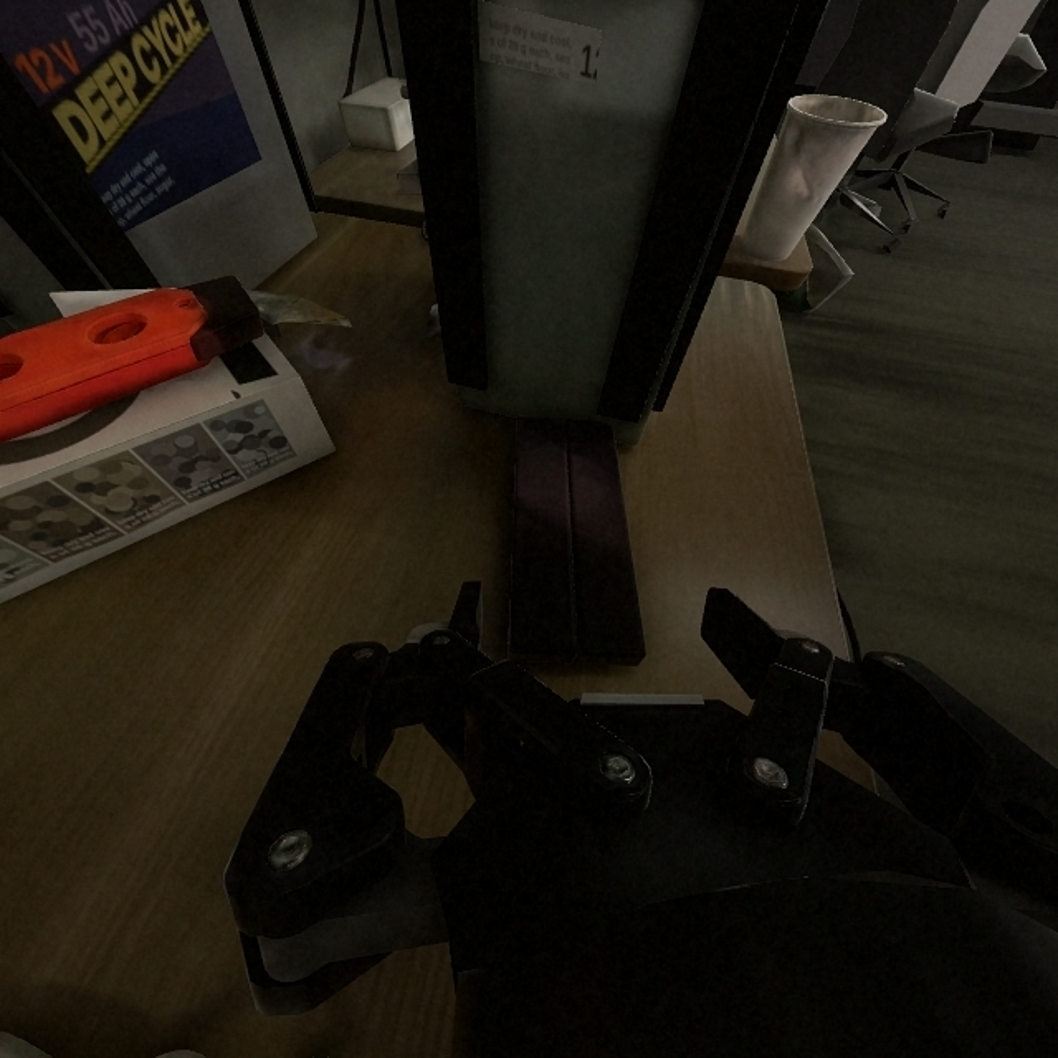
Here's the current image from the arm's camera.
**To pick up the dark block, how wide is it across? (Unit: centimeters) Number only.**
6

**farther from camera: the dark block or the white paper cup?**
white paper cup

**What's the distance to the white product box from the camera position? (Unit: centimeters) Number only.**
22

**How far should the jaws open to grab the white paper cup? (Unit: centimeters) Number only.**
7

